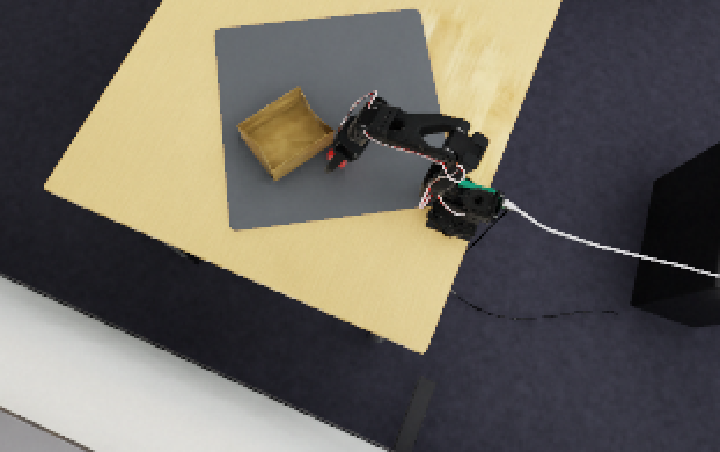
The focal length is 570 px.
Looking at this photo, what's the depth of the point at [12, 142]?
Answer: Maybe 1.75 m.
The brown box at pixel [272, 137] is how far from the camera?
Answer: I'd estimate 0.99 m.
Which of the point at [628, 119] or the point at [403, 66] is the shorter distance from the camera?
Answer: The point at [403, 66], by the look of it.
